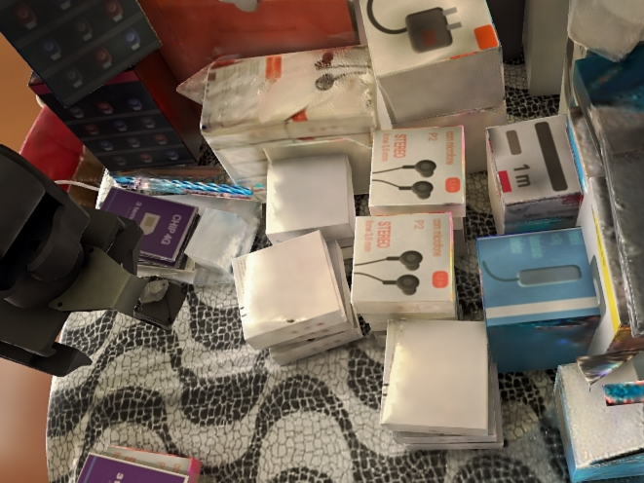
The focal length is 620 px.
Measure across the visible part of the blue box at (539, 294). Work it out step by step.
Physical size ≈ 11.2 cm
Endpoints: (532, 230), (548, 368)
Size in the image = sqrt((548 - 532)^2 + (368 - 230)^2) = 139 px
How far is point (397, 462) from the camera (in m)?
0.485
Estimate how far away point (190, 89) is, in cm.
55.1
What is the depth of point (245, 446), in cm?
51.1
